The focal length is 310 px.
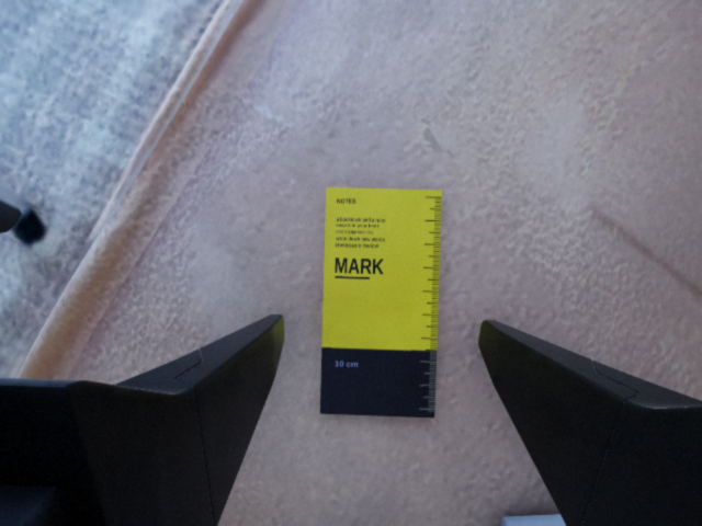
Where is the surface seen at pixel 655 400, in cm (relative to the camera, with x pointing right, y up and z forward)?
(5.5, -2.5, 5.6)

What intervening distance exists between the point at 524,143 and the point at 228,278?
141 millimetres

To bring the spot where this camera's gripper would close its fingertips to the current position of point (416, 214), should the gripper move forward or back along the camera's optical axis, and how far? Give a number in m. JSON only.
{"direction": "forward", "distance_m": 0.023}

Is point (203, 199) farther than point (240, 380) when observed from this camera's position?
Yes

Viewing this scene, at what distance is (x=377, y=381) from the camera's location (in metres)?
0.133

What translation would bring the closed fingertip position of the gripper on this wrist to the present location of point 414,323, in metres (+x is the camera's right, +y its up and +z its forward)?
(0.016, -0.002, 0.023)

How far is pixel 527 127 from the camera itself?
13.2 centimetres

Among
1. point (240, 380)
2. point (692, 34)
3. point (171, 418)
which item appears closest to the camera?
point (171, 418)

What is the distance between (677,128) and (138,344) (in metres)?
0.251

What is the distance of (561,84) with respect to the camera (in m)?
0.132

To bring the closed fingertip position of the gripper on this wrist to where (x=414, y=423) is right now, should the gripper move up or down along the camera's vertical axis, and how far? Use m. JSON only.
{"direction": "down", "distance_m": 0.046}

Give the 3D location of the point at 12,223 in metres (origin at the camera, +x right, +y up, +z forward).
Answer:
(-0.140, 0.017, 0.128)

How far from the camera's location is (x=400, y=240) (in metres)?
0.132

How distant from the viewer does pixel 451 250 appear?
134 mm

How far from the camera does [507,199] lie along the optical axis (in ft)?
0.436

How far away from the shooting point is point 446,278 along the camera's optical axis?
13.4cm

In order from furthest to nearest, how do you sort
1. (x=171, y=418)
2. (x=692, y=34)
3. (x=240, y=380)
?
(x=692, y=34), (x=240, y=380), (x=171, y=418)

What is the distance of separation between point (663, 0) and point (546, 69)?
0.185ft

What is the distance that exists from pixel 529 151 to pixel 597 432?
11.2 centimetres

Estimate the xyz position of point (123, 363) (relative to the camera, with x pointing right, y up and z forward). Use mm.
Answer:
(-101, -45, 137)

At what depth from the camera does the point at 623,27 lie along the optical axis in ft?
0.430

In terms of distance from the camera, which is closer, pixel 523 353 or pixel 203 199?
pixel 523 353

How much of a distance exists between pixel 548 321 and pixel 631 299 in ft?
0.119

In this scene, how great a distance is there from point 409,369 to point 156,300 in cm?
11.5

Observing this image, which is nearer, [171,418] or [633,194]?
[171,418]

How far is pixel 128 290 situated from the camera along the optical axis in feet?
0.447

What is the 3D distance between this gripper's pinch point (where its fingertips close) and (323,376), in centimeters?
4.2
